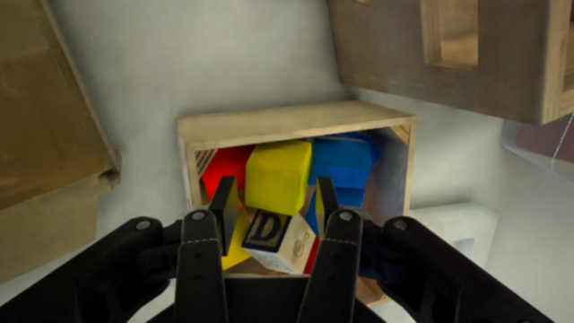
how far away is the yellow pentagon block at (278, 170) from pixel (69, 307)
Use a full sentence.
The real-world distance between pixel (69, 307) and the yellow pentagon block at (278, 170) is approximately 0.105 metres.
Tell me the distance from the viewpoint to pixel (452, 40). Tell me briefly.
The image puts pixel (452, 40) at a depth of 0.242 metres.
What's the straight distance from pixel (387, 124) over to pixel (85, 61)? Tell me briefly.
The Euclidean distance from pixel (387, 124) to pixel (85, 61) measures 0.168 metres.
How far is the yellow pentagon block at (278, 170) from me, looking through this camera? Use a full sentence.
The range from the camera to the yellow pentagon block at (278, 170) is 0.172 metres.
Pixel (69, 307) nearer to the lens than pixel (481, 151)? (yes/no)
Yes
